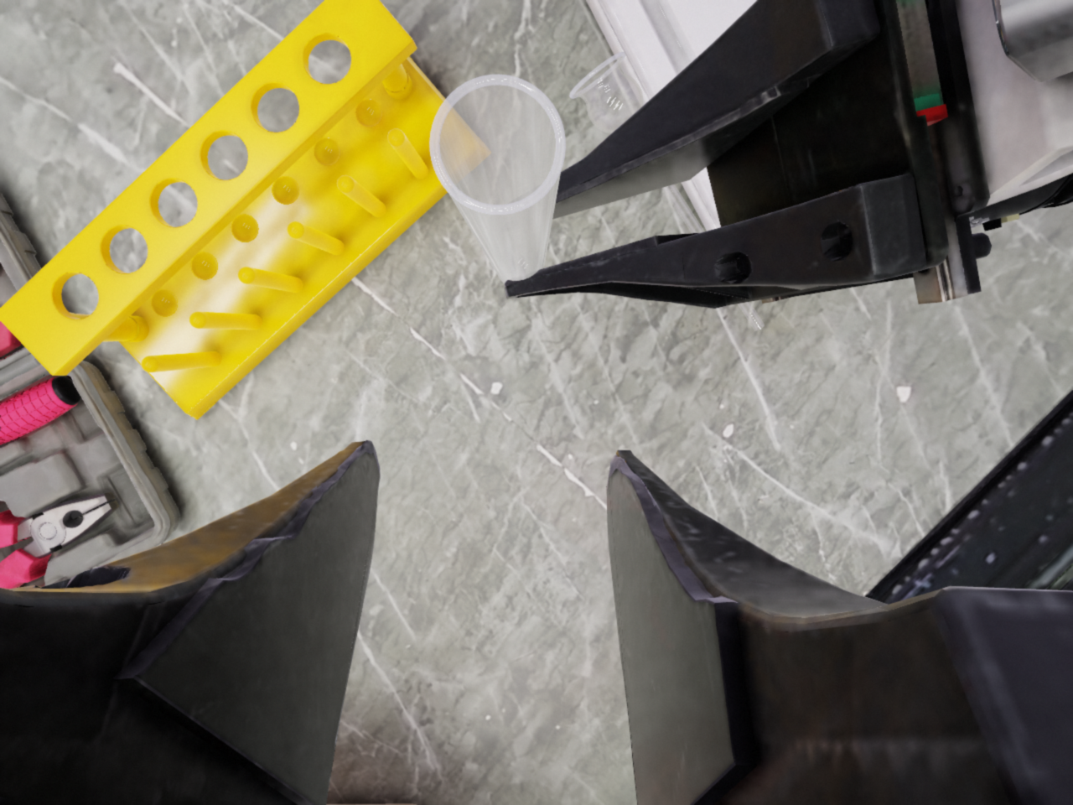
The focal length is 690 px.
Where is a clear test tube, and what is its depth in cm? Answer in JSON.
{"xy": [517, 175], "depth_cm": 15.0}
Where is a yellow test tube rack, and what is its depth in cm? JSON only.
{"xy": [296, 237], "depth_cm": 32.7}
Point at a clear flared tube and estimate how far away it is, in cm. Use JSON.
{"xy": [603, 90], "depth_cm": 36.9}
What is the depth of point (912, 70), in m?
0.145
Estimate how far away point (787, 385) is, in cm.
41.6
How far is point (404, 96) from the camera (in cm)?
38.3
